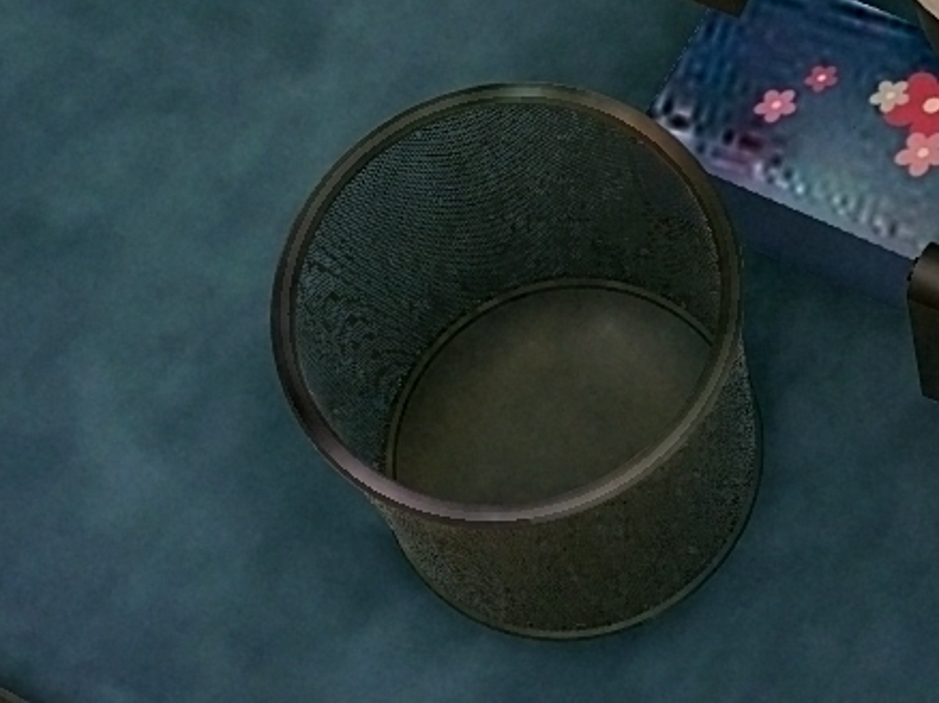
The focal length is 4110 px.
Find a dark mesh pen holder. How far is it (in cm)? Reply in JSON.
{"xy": [624, 410], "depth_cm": 87.9}
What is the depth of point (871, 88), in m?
0.869
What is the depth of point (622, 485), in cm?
77.1
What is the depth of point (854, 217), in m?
0.857
